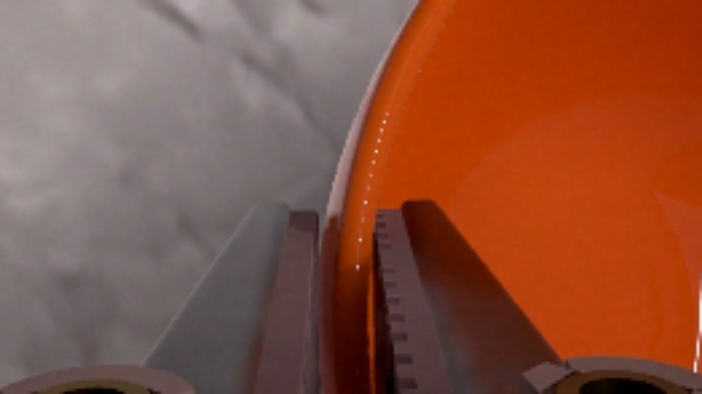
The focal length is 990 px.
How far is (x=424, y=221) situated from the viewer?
0.098 m

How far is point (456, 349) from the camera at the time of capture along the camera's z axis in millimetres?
64

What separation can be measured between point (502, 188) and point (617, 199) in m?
0.022

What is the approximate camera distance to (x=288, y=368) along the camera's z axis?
0.064 m

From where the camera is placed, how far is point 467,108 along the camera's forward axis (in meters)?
0.143

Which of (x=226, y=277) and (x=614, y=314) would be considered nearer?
(x=226, y=277)

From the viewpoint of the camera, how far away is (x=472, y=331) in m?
0.067

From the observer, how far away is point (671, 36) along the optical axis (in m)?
0.150

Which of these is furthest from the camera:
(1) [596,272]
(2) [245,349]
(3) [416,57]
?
(1) [596,272]

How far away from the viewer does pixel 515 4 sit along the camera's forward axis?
0.430 ft

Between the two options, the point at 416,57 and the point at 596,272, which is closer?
the point at 416,57

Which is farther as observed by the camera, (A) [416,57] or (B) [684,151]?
(B) [684,151]

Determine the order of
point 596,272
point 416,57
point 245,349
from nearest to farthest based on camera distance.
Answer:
point 245,349, point 416,57, point 596,272

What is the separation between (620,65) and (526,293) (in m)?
0.038

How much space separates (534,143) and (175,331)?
0.097 metres

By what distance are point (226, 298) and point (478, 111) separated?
3.08 inches

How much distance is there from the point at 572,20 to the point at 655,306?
51 mm

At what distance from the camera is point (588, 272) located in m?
0.157

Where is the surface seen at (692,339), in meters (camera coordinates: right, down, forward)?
(0.057, 0.024, 0.163)

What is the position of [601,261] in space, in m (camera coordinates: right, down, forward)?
(0.040, 0.010, 0.159)

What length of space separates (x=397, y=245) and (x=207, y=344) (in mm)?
31

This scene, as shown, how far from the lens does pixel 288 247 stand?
9.2 centimetres

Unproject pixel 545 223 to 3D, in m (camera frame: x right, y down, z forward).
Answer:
(0.030, 0.004, 0.155)
